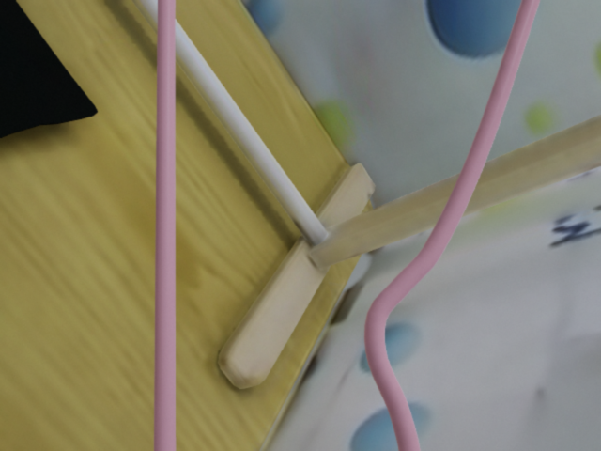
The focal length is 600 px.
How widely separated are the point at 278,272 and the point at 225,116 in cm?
9.2

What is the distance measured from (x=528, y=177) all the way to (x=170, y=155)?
21.2 centimetres

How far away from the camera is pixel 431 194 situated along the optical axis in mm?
320

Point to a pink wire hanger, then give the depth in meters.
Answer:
(462, 198), 0.115 meters

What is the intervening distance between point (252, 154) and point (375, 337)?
9.52 inches

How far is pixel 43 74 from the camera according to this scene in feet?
0.819

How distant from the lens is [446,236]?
113 mm

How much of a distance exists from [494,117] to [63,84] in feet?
0.652

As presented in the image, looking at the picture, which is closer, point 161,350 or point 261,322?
point 161,350

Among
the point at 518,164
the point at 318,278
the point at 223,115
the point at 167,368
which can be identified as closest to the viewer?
the point at 167,368

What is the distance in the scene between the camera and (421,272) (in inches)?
4.37

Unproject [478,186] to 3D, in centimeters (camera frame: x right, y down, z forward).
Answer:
(8.7, -1.9, 29.4)

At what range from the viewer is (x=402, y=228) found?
1.058 feet

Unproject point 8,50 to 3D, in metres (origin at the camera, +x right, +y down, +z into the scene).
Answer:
(-0.117, -0.071, 0.241)

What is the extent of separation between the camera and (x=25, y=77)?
24.3cm

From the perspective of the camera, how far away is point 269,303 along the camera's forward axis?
0.314 metres

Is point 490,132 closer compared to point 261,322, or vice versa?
point 490,132

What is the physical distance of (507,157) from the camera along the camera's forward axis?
0.301 metres
